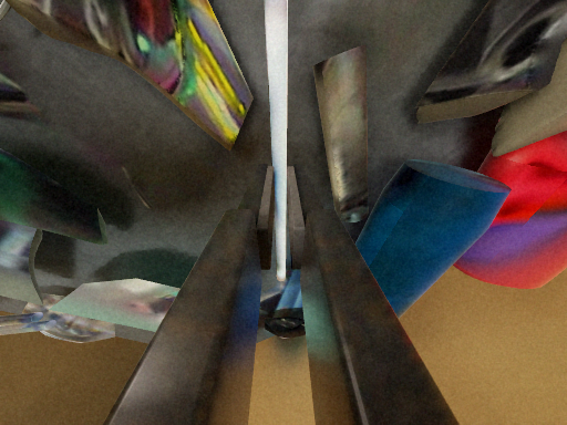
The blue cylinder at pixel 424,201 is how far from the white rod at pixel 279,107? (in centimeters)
12.6
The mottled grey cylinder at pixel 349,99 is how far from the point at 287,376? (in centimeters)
57.0
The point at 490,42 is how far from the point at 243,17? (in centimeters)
16.0
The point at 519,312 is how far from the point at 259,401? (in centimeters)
55.8
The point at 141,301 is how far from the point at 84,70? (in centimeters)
26.4
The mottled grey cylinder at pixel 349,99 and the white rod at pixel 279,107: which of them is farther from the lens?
mottled grey cylinder
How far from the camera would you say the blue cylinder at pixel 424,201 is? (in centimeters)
12.6
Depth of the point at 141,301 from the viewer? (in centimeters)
23.7
